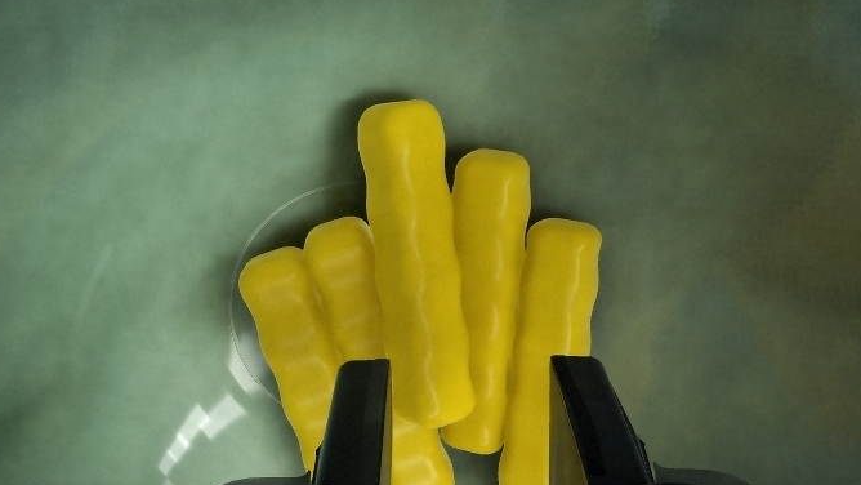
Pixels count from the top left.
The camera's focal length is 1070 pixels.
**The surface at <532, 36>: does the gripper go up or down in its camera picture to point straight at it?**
Direction: up.

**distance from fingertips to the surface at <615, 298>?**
Something like 55 millimeters.

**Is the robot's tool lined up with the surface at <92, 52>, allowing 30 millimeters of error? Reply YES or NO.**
NO

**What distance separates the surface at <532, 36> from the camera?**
About 161 millimeters from the camera.

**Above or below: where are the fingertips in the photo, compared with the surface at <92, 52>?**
In the photo, the fingertips are below the surface at <92, 52>.

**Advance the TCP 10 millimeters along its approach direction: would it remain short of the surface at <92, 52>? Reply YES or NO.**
YES

